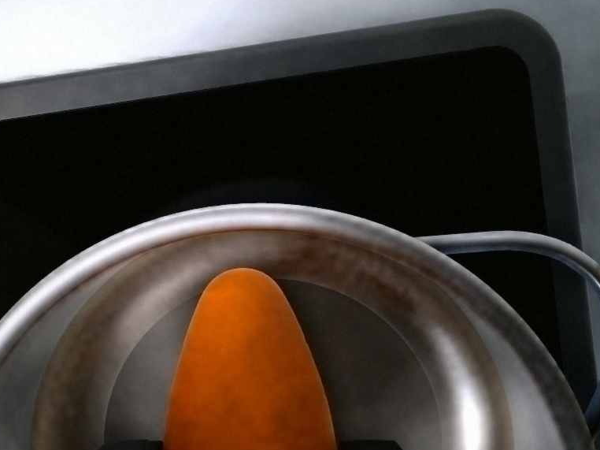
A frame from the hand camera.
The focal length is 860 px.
- From this vantage point, how far off is point x=534, y=199?
- 19.9 centimeters
- For this image, determine the depth of point x=374, y=357.
- 20.2 centimeters
- Point x=98, y=314 is how far from the camera?
- 19.7 centimeters
